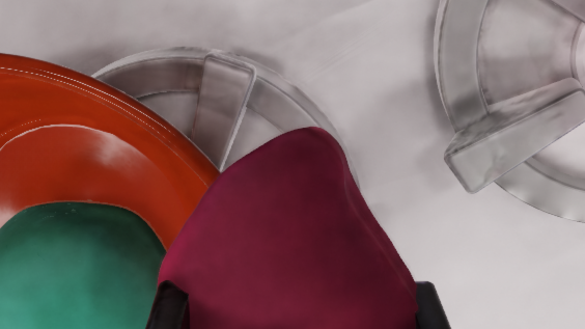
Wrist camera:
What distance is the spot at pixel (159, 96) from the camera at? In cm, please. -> 26.3
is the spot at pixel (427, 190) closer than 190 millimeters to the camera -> No.
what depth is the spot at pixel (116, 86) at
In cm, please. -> 25.5
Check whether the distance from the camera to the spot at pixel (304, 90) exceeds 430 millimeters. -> No.
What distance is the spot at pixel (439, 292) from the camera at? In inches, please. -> 11.3
